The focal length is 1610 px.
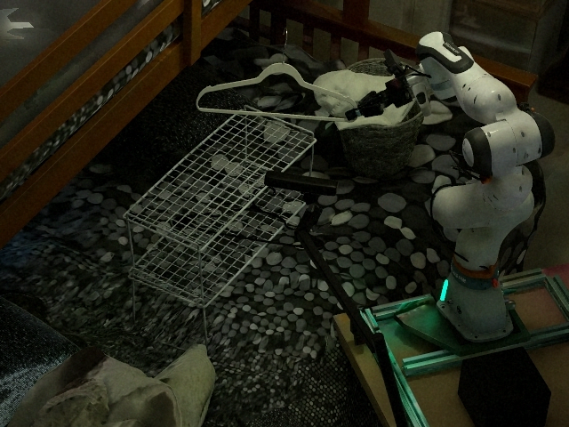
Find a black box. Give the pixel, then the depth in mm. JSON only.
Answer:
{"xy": [504, 402], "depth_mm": 3906}

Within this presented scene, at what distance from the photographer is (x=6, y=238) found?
11.610ft

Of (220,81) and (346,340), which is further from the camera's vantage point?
(220,81)

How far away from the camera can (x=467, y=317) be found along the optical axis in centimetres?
415.3

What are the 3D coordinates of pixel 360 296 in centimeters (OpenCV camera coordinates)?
(20.9, 22.8, 441.4)

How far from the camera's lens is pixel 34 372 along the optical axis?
3.982 metres

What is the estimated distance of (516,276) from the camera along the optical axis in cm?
438.5

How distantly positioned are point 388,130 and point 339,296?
0.923 m

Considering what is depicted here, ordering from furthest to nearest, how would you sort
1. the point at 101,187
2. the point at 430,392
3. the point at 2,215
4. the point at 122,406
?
the point at 101,187 → the point at 430,392 → the point at 122,406 → the point at 2,215

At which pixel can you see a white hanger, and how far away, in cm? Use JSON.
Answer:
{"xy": [277, 68], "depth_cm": 413.8}

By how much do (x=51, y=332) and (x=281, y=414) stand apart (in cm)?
61.9

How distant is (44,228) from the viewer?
14.826 ft

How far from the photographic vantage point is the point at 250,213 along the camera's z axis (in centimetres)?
461.6

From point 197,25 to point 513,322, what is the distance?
3.701 feet

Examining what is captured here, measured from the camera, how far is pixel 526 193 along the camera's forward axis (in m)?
3.769

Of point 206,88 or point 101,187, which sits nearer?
point 206,88

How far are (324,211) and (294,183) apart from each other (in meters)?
0.805

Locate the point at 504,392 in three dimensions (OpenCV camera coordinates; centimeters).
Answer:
(53.7, 43.8, 393.0)

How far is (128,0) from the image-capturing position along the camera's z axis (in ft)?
11.993
